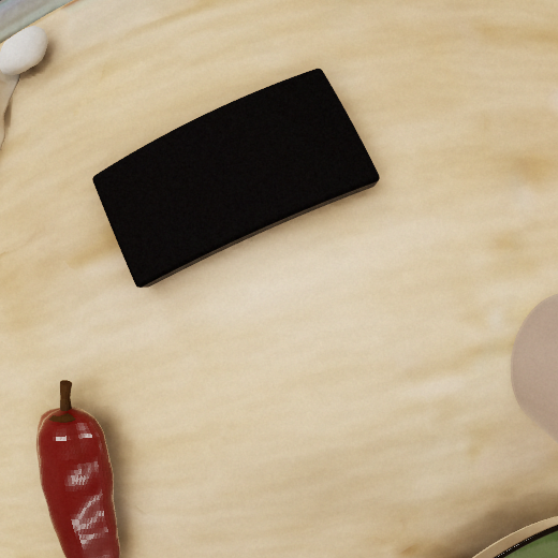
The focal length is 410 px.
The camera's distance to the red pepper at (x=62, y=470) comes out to 174 mm.
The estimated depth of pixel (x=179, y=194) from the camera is 188 mm.
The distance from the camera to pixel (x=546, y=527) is 149 mm.
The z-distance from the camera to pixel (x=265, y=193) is 186 mm.
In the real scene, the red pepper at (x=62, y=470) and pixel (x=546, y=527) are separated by 255 mm, point to point.
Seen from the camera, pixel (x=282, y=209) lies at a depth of 185 mm.
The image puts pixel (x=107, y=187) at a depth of 191 mm.
